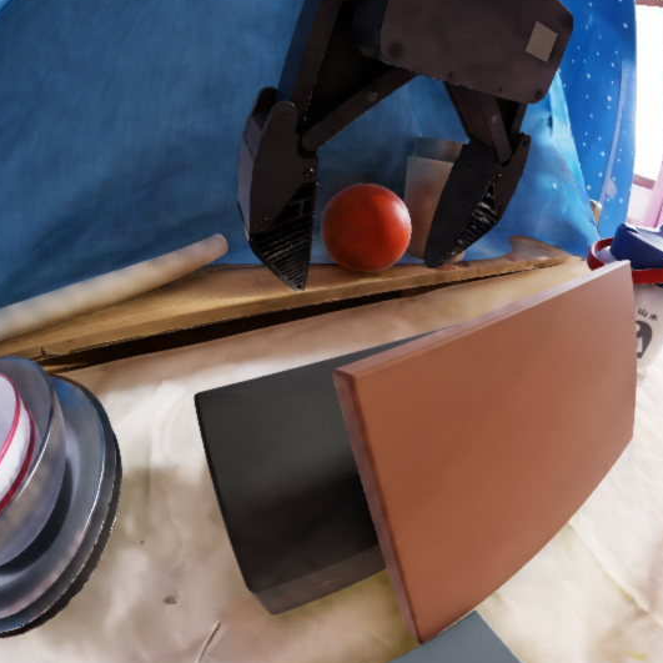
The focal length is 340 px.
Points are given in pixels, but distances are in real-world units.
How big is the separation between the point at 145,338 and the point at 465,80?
0.875ft

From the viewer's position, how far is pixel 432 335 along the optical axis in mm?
99

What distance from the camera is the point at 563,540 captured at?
131mm

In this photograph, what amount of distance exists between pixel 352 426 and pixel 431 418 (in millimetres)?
22

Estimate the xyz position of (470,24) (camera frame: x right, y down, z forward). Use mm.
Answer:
(39, -91, 66)

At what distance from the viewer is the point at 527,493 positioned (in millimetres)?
112

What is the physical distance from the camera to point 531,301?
0.110 meters

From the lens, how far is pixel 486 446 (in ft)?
0.326

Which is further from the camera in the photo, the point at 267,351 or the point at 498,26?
the point at 267,351

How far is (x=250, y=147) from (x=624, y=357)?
0.725 ft

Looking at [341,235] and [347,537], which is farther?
[341,235]

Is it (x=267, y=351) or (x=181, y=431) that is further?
(x=267, y=351)

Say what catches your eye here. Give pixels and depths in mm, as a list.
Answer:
- book [536,430]: 111 mm
- round fruit [362,220]: 227 mm
- long beige roll [14,321]: 155 mm
- plate [64,582]: 77 mm

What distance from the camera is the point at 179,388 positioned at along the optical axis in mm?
227

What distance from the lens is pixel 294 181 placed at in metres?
0.112

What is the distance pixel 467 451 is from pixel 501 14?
140 mm

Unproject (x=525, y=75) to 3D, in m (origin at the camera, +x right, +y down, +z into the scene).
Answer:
(0.068, -0.093, 0.084)

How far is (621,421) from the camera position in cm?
15.3
